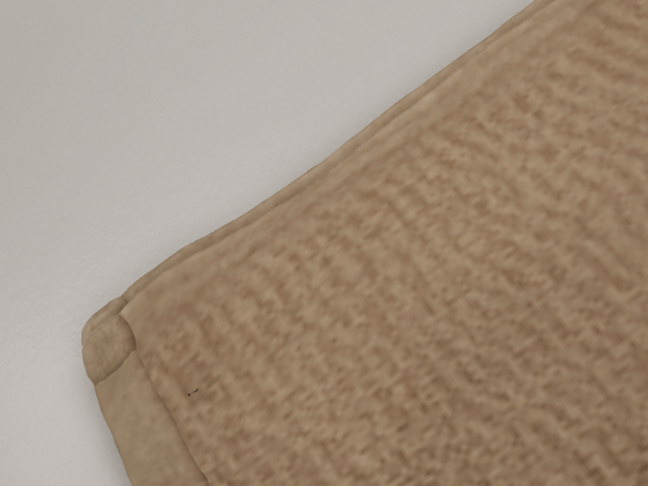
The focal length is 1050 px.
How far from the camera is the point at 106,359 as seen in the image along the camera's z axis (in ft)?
0.987

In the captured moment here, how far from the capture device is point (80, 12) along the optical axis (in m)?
0.409

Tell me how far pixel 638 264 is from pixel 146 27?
0.212m

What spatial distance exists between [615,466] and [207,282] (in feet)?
0.412

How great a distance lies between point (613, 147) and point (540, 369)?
6.3cm

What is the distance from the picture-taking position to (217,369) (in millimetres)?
295

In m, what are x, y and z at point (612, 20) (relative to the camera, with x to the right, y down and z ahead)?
(0.082, -0.063, 0.290)

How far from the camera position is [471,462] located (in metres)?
0.257

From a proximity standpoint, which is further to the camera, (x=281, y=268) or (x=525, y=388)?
(x=281, y=268)

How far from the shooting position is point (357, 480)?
0.264m

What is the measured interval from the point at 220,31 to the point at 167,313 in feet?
0.385

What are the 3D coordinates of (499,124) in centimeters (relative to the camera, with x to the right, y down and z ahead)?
(4.9, -3.3, 29.2)

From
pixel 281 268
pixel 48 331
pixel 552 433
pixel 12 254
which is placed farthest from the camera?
pixel 12 254

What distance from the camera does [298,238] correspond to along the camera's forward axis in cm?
29.8

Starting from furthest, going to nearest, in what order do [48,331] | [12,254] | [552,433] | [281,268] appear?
[12,254]
[48,331]
[281,268]
[552,433]

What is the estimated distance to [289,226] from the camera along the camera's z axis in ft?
0.990

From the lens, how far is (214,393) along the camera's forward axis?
29.3 centimetres

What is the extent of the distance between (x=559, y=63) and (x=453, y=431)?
0.108 m

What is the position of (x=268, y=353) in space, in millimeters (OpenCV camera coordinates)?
(-15, 30, 291)

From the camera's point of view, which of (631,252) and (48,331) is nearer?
(631,252)

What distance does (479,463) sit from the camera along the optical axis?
10.10 inches

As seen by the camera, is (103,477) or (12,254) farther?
(12,254)
